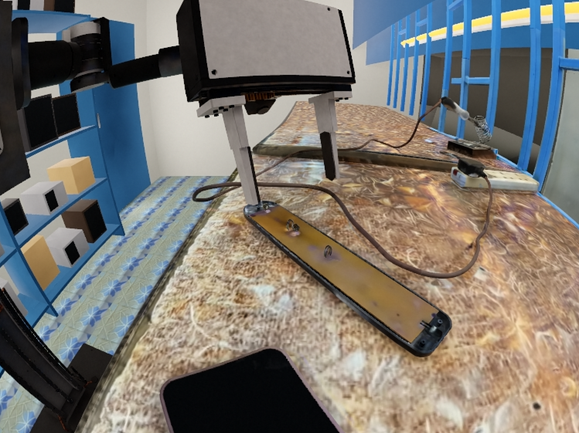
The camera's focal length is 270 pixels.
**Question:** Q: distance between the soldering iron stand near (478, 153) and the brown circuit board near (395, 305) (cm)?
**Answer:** 54.5 cm

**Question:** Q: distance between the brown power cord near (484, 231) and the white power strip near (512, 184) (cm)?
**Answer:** 24.3 cm

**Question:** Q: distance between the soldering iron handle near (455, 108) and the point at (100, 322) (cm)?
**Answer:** 191.7 cm

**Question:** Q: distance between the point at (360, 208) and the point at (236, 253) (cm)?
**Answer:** 16.3 cm

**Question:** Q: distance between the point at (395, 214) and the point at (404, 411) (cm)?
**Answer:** 23.3 cm

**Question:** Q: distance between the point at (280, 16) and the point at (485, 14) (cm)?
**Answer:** 95.4 cm

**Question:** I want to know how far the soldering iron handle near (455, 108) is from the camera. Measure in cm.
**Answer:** 47.5 cm

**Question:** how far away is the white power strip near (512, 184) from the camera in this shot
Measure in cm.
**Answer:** 38.5 cm

